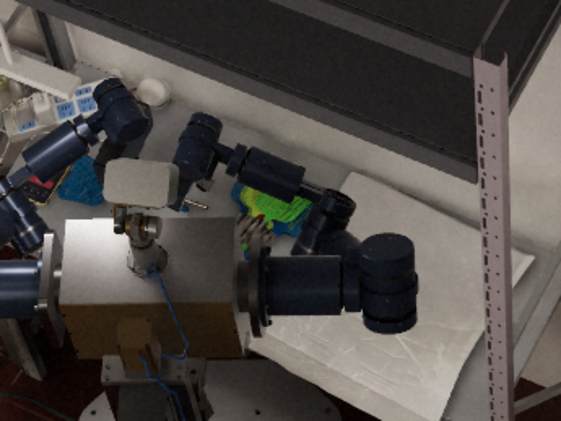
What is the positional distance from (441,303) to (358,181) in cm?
31.3

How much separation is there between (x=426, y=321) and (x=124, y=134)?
668 mm

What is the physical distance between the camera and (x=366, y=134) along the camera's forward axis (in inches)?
139.51

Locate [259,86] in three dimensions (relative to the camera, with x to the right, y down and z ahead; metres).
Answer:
(-0.032, -0.188, 3.592)

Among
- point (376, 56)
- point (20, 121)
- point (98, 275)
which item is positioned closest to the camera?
point (376, 56)

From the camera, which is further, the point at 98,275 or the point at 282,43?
the point at 98,275

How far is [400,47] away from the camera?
328.3 centimetres

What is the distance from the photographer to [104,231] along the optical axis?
157.88 inches

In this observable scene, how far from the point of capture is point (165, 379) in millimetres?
3900

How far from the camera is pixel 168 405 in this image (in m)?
3.912

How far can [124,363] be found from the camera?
387.4 centimetres

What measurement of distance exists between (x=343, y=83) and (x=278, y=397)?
52.08 inches

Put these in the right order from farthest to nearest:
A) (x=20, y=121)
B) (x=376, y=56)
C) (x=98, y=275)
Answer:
(x=20, y=121), (x=98, y=275), (x=376, y=56)

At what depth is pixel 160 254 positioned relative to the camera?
13.013ft

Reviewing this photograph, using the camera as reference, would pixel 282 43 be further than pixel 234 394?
No

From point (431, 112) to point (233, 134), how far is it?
121.7cm

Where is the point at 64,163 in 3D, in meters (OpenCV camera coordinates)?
(-0.397, -0.087, 4.335)

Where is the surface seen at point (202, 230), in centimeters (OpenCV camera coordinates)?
(-13.2, 3.3, 399.4)

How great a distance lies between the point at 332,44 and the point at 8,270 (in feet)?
2.591

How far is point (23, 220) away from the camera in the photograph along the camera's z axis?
432.6cm

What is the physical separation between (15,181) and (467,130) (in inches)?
44.74

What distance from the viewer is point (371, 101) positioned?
11.612ft
